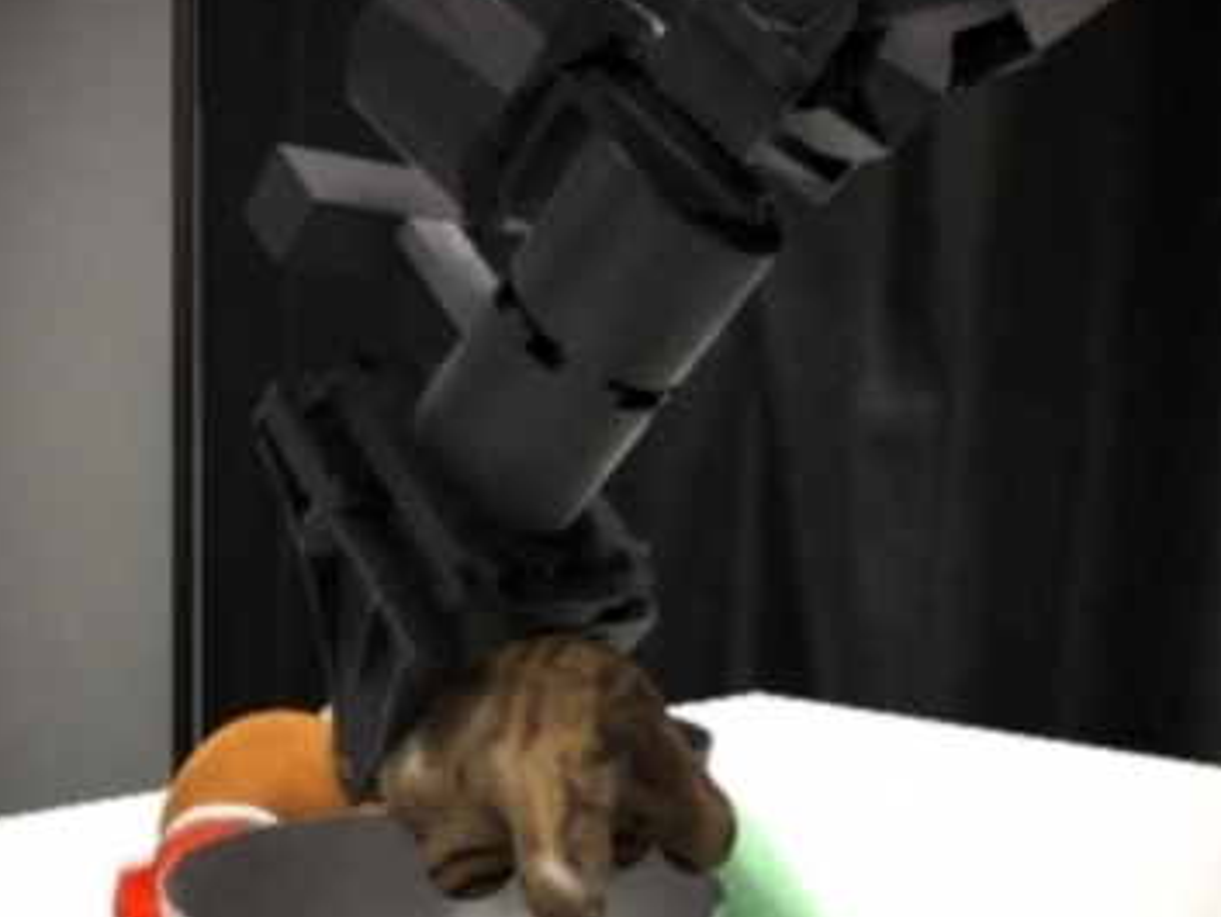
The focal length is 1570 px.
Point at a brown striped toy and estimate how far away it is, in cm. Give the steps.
Position in the image: (524, 769)
Endpoints: (428, 875), (670, 713)
Size in pixels = √((670 − 428)² + (875 − 713)²) = 291 px
True size ≈ 8.5 cm
Distance from the camera = focal length × true size ÷ size in pixels = 1570 × 8.5 ÷ 291 = 45.9 cm
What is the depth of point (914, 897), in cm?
72.1
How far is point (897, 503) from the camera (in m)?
1.43
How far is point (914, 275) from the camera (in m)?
1.40
